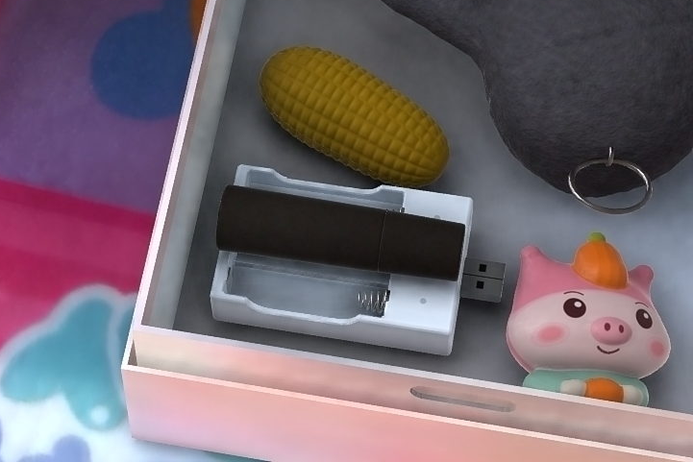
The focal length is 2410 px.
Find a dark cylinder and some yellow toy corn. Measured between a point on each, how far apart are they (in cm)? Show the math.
Dark cylinder: pixel (318, 236), depth ≈ 73.0 cm
Yellow toy corn: pixel (375, 143), depth ≈ 76.2 cm
Difference across the image ≈ 3.4 cm
Depth difference = 76.2 − 73.0 = 3.2 cm
Total distance = √(difference across the image² + depth difference²) = √(3.4² + 3.2²) = 4.7 cm
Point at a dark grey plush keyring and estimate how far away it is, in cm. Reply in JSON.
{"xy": [584, 58], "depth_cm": 72.5}
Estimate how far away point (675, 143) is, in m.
0.733
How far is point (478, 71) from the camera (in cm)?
80.4
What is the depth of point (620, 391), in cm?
70.8
